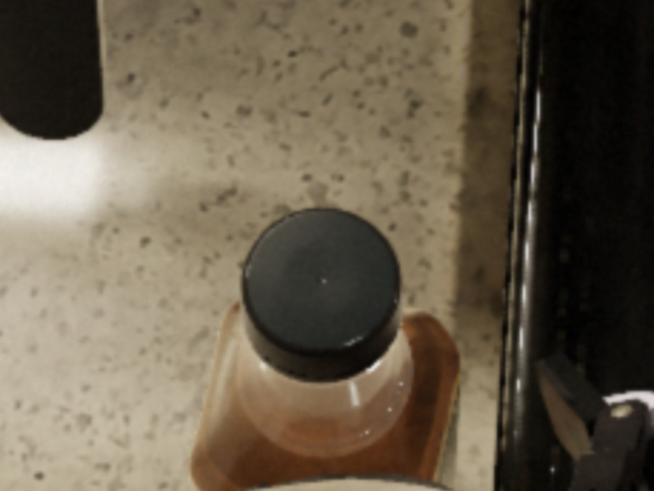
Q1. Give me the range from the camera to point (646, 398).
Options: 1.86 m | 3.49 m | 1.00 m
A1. 1.00 m

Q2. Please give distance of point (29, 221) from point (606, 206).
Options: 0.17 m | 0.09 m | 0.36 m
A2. 0.17 m

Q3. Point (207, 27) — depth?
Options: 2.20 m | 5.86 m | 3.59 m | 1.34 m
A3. 1.34 m

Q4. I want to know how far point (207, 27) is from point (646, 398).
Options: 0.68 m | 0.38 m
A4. 0.38 m

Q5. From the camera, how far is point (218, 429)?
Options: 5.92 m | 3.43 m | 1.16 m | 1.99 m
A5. 1.16 m

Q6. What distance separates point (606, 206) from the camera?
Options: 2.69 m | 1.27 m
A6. 1.27 m

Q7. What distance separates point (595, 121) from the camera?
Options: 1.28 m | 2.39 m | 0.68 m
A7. 1.28 m

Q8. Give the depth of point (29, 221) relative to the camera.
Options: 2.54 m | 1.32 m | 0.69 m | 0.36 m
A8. 1.32 m

